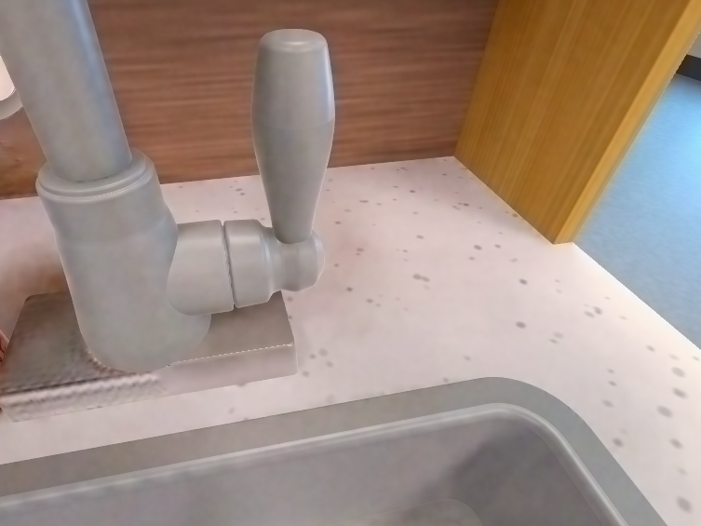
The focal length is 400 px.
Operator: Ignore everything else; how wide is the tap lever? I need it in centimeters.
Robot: Roughly 2.1 cm.
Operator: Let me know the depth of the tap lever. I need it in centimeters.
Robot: About 8.9 cm from the camera.
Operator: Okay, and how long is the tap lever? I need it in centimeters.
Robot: 5.4 cm, roughly.
